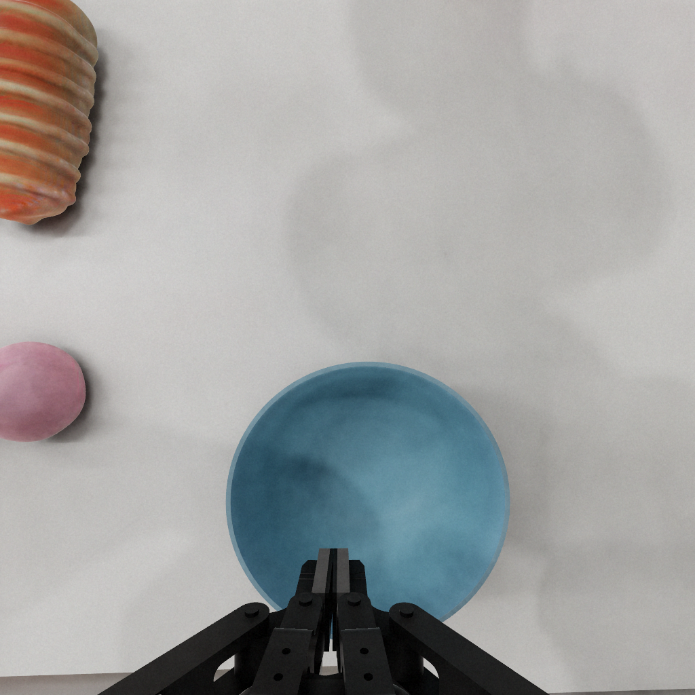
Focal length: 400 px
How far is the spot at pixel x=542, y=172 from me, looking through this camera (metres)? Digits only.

0.289

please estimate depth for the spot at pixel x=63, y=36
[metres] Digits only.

0.256

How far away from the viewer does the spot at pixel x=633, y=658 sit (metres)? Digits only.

0.290

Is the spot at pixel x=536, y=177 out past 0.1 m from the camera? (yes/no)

Yes.

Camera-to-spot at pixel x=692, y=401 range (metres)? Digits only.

0.289

